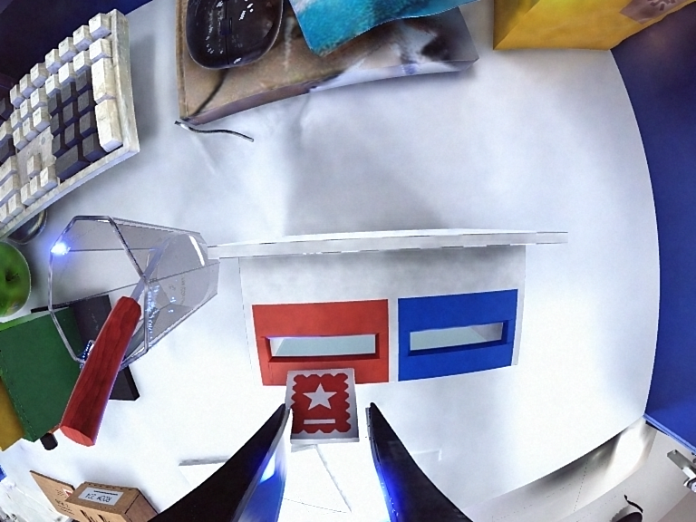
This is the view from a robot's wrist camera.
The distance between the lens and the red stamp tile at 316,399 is 10cm.
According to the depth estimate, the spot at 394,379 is 13cm from the camera.
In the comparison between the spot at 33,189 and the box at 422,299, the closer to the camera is the box at 422,299.
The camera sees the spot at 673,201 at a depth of 19cm.
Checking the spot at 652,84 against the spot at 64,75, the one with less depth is the spot at 64,75.
